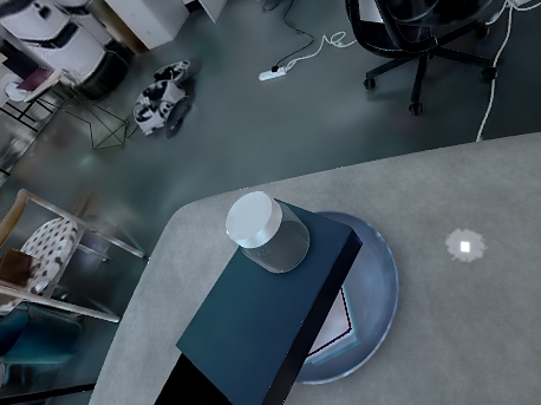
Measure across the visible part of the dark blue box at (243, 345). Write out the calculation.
Real span ~ 16.2 cm
Endpoints: (191, 319), (298, 372)
Apparent span = sqrt((298 - 191)**2 + (372 - 319)**2) = 119 px
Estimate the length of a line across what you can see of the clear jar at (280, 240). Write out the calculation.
Real span ~ 7.3 cm
Endpoints: (259, 264), (299, 220)
Apparent span = sqrt((299 - 259)**2 + (264 - 220)**2) = 59 px
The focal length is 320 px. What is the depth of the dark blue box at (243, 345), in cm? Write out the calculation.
Depth = focal length * real span / apparent span = 320 * 16.2 / 119 = 43.6 cm
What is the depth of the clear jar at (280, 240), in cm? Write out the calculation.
Depth = focal length * real span / apparent span = 320 * 7.3 / 59 = 39.6 cm
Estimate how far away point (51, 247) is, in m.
1.472
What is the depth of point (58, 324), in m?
1.602
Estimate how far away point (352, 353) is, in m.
0.434
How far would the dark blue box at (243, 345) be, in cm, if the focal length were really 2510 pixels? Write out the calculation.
Depth = focal length * real span / apparent span = 2510 * 16.2 / 119 = 341.7 cm
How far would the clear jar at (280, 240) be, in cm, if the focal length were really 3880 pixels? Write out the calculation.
Depth = focal length * real span / apparent span = 3880 * 7.3 / 59 = 480.1 cm
